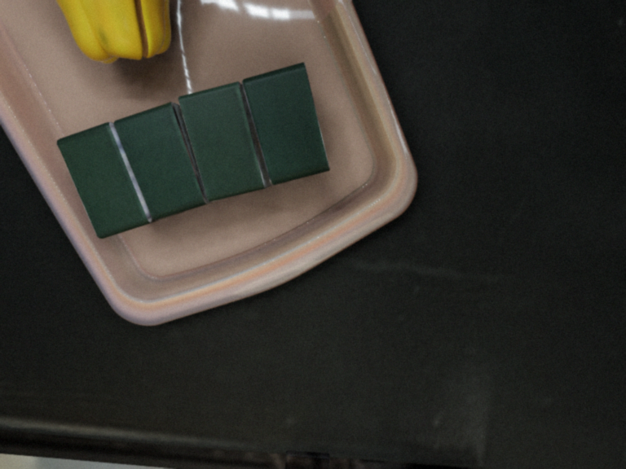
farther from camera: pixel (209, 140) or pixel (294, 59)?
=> pixel (294, 59)
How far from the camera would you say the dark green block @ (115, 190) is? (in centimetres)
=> 12.9
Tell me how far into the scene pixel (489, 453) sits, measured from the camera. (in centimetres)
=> 19.1
